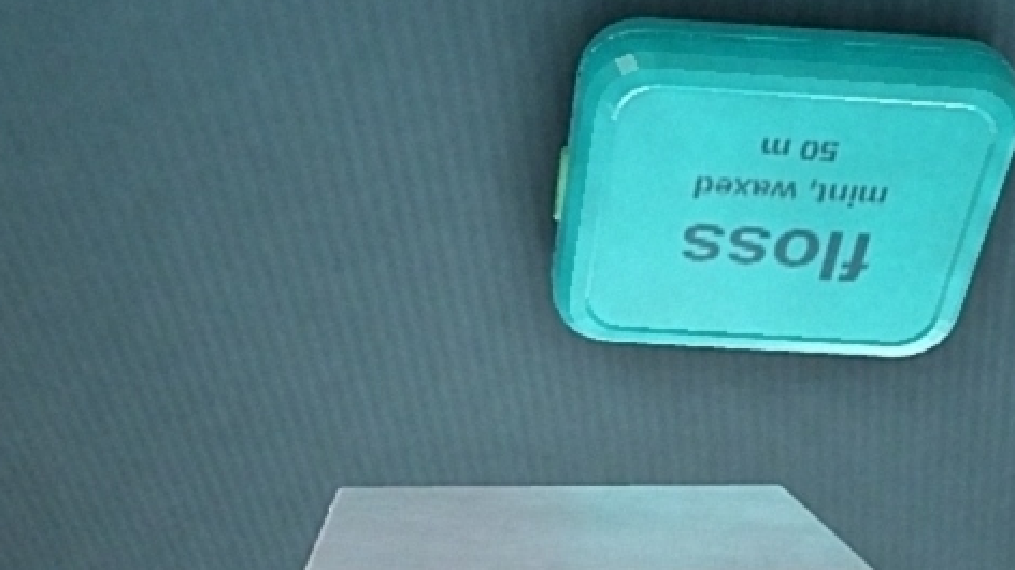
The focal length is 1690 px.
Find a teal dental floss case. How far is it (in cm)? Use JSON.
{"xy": [854, 138], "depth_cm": 19.6}
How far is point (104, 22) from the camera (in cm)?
19.8
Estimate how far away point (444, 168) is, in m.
0.213
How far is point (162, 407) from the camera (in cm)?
23.9
